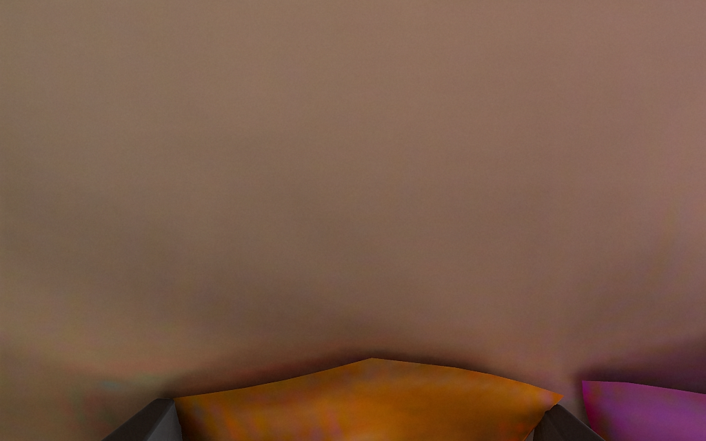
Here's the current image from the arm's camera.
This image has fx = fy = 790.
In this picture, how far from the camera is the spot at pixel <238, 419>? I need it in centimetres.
11 centimetres

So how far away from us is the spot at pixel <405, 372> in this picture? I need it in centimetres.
10 centimetres

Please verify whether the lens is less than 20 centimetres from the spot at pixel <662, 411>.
yep

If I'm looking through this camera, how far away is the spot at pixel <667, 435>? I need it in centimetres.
10 centimetres

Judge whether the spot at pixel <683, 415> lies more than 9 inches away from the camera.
nope

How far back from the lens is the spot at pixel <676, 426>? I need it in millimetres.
102 millimetres

